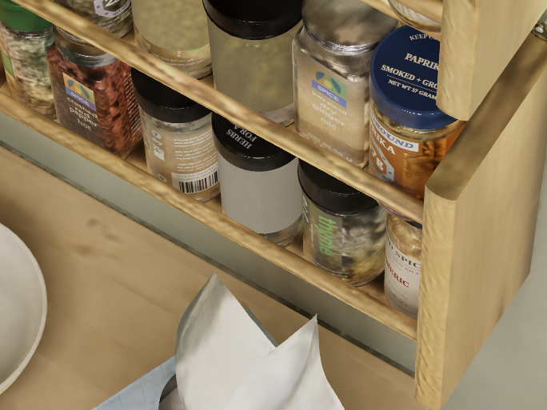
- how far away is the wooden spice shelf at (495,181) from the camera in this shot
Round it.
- 1.2 meters
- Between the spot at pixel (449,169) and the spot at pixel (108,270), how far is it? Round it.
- 0.5 meters
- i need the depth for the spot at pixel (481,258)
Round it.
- 1.2 meters
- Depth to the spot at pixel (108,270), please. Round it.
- 1.6 meters
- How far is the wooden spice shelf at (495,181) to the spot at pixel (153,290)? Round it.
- 0.4 meters
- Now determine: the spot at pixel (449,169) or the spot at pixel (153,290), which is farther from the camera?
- The spot at pixel (153,290)
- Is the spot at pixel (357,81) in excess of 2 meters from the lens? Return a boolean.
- False
